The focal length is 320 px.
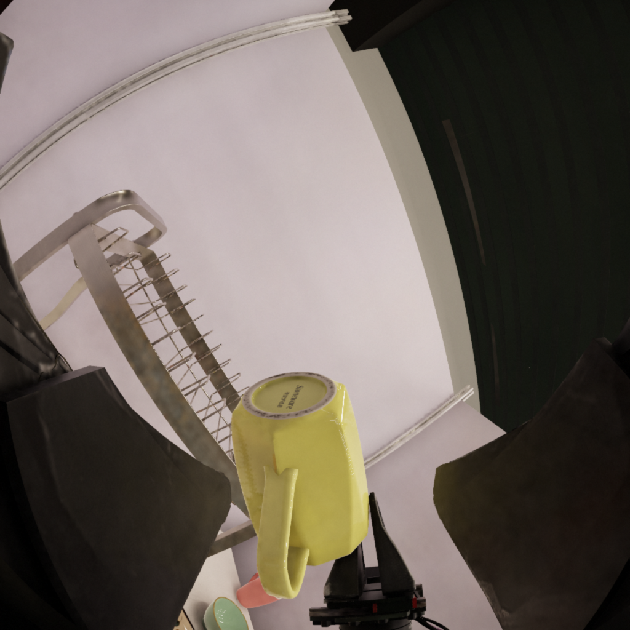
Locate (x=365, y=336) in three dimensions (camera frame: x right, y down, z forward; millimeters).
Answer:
(136, 57, 840)

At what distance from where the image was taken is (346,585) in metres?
0.157

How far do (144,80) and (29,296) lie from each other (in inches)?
20.36

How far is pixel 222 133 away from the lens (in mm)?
564

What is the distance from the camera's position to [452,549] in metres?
0.618

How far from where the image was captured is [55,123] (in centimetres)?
39.3

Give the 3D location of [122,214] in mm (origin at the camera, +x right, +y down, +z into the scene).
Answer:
(-392, -204, 541)

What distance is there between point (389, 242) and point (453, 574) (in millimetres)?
880

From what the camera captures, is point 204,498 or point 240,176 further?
point 240,176

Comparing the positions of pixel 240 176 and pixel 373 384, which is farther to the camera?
pixel 373 384

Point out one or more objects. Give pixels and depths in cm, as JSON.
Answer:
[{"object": "pale yellow mug", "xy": [300, 458], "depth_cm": 14.5}, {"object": "silver dish rack", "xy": [178, 409], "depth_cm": 27.4}]

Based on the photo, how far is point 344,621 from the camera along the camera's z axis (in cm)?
13.9

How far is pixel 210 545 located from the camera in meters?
0.070

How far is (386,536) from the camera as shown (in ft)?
0.576

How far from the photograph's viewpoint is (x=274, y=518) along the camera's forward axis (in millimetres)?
130

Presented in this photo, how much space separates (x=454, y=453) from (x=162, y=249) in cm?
98.8

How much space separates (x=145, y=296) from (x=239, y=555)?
0.877 metres

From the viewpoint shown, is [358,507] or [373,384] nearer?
[358,507]
